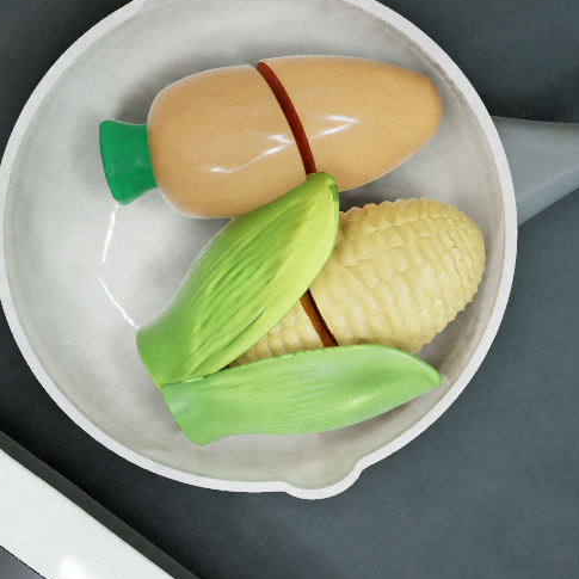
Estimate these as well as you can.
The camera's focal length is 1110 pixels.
In camera coordinates, point <402, 166> has a depth of 10.9 inches.
From the lens, point <385, 281> is about 9.5 inches away.
The camera's distance to point <271, 365> comes out to 9.6 inches.
The range from the camera to point <219, 537> is 11.9 inches.
Along the camera's viewing axis, point <68, 426> is 11.6 inches out.
Seen from the camera, point <201, 417> lies at a depth of 10.1 inches.
Relative to the camera, point <133, 259> sits at a depth of 11.1 inches.
The distance from point <201, 417> to point <402, 166> is 3.1 inches.
